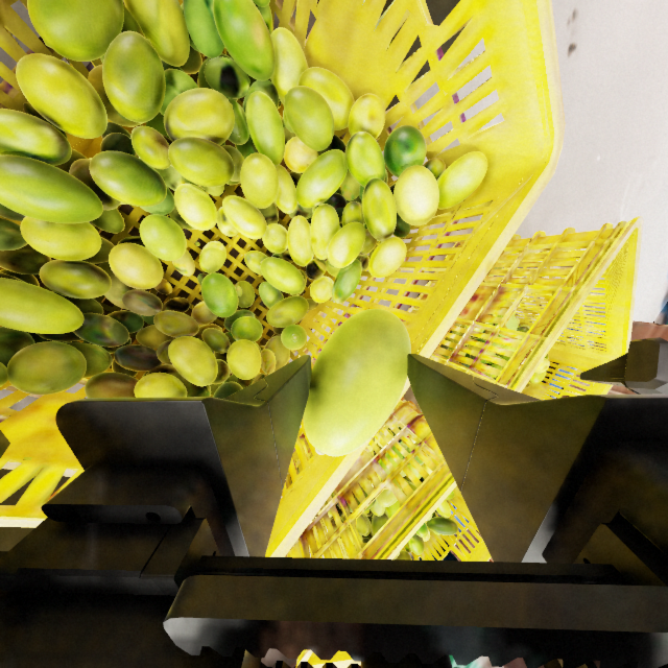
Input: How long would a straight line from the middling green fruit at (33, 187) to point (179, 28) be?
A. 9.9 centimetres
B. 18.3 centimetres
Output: B. 18.3 centimetres
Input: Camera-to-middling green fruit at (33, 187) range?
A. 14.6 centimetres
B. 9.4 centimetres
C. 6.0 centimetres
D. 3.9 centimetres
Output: A. 14.6 centimetres
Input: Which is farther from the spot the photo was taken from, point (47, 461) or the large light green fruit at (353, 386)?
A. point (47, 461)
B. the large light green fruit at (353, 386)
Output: A. point (47, 461)
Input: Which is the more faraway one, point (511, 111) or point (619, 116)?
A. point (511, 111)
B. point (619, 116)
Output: B. point (619, 116)
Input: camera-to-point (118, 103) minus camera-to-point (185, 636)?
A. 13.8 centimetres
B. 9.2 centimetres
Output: A. 13.8 centimetres
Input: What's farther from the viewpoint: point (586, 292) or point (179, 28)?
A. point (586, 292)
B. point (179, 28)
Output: A. point (586, 292)
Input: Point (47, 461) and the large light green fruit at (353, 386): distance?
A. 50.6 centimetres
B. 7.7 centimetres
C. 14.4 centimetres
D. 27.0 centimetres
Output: D. 27.0 centimetres
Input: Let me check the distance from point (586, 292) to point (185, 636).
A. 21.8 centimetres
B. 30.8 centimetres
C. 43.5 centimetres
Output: C. 43.5 centimetres
